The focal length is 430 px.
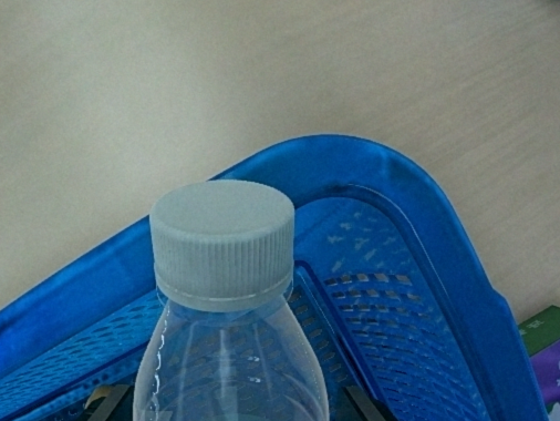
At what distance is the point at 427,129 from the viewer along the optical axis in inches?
8.63

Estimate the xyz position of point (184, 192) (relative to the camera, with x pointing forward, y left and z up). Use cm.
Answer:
(9.7, 2.2, 0.4)

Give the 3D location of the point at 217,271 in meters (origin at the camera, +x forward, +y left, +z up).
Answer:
(0.080, 0.012, -0.012)

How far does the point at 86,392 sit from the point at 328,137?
0.197 meters

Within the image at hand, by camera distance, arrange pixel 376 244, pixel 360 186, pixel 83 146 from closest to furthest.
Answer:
pixel 360 186
pixel 376 244
pixel 83 146

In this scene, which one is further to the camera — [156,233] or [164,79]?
[164,79]

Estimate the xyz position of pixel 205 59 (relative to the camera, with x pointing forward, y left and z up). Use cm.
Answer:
(21.9, 3.9, 8.2)

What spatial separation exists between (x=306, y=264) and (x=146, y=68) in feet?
0.444

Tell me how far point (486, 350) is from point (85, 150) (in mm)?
211

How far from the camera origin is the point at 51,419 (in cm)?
20.9

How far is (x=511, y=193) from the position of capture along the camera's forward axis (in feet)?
0.719

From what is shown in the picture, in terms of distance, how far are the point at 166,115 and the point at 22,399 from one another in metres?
0.174

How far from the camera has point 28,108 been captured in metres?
0.217

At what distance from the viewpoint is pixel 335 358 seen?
213 mm

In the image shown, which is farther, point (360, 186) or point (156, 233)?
point (360, 186)

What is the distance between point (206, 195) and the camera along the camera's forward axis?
0.095m

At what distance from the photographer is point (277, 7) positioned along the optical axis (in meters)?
0.220

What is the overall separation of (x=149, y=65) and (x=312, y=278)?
0.470ft

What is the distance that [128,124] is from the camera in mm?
217

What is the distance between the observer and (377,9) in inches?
8.68

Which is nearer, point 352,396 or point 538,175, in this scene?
point 352,396

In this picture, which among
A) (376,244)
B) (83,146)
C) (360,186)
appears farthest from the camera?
(83,146)

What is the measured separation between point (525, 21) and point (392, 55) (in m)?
0.099
